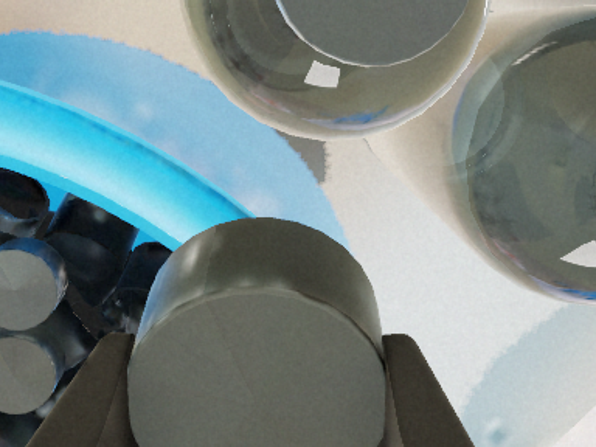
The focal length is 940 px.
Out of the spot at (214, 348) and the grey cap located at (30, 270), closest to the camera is the spot at (214, 348).
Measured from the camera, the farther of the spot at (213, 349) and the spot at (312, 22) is the spot at (312, 22).
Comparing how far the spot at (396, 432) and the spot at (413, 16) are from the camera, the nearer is the spot at (396, 432).
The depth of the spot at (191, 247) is 106 mm.
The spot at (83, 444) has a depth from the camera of 82 mm.
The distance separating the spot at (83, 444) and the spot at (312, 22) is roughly 69 mm.
